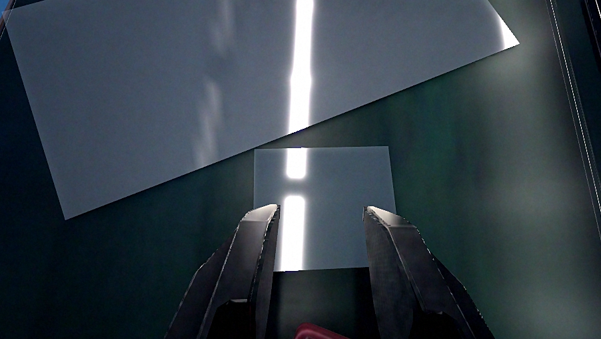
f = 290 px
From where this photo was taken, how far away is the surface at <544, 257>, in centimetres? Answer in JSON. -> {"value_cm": 12.5}
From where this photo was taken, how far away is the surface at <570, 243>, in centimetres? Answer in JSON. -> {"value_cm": 12.6}
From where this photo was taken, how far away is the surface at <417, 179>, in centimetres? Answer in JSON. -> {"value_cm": 13.4}
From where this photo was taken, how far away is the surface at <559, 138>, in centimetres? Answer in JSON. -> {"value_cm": 14.0}
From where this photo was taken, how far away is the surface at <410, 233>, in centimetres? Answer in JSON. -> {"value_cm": 7.1}
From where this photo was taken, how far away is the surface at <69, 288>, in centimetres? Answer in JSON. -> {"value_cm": 12.0}
